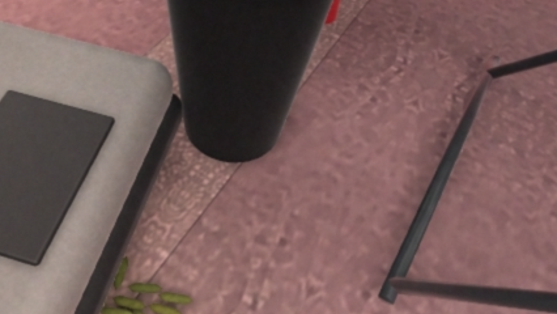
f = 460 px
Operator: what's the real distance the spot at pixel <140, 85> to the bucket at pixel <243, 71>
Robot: distance from the spot at pixel <140, 85> to the bucket at pixel <243, 71> is roughly 14.5 cm
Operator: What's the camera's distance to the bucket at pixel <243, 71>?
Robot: Seen from the camera, the bucket at pixel <243, 71> lies at a depth of 58.0 cm.
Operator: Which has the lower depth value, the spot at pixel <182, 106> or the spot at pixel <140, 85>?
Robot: Between the spot at pixel <182, 106> and the spot at pixel <140, 85>, the one closer to the camera is the spot at pixel <140, 85>.
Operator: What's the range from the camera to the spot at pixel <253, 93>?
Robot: The spot at pixel <253, 93> has a depth from the camera of 62.4 cm.
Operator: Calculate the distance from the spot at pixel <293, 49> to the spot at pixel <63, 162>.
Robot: The Euclidean distance from the spot at pixel <293, 49> to the spot at pixel <63, 162> measures 30.9 cm.
